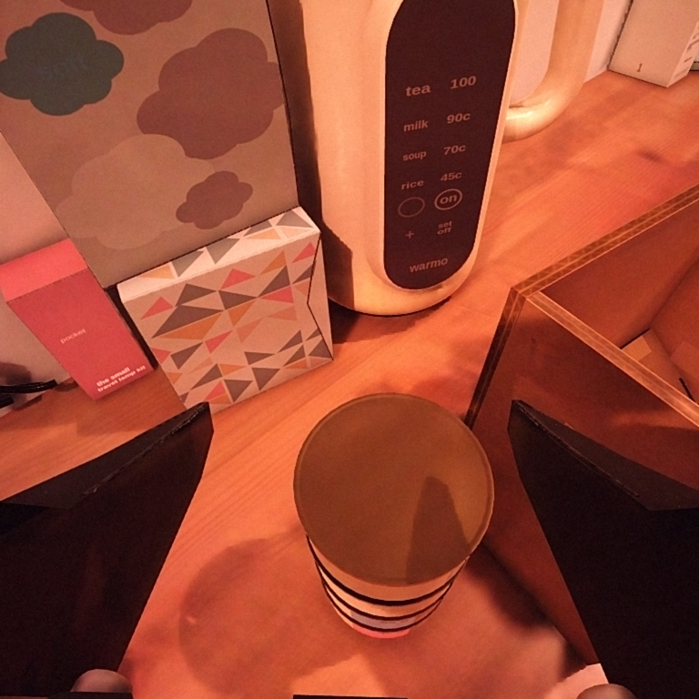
**Question:** Let me know the depth of pixel <21, 431>.
(A) 21.7 centimetres
(B) 32.5 centimetres
**Answer:** B

**Question:** The black cord at <11, 388> from the can at <375, 455>, distance?
(A) 27.5 centimetres
(B) 48.3 centimetres
**Answer:** A

**Question:** For this image, is the camera closer to the can at <375, 455> or not, when compared with the patterned box at <273, 316>?
(A) No
(B) Yes
**Answer:** B

**Question:** Compared with the black cord at <11, 388>, is pixel <674, 523> closer to the camera?
(A) Yes
(B) No
**Answer:** A

**Question:** Pixel <184, 675> is how far from the camera?
(A) 41.3 centimetres
(B) 7.4 centimetres
(C) 23.3 centimetres
(D) 13.2 centimetres
**Answer:** C

**Question:** Who is nearer to the camera, pixel <411, 283> or pixel <256, 310>?
(A) pixel <411, 283>
(B) pixel <256, 310>
**Answer:** B

**Question:** Estimate depth: pixel <204, 310>.
(A) 55.5 centimetres
(B) 25.8 centimetres
**Answer:** B

**Question:** What's the as-the-crow-flies distance from pixel <411, 283> to the patterned box at <273, 316>?
(A) 10.0 centimetres
(B) 28.3 centimetres
(C) 16.8 centimetres
(D) 47.7 centimetres
**Answer:** A

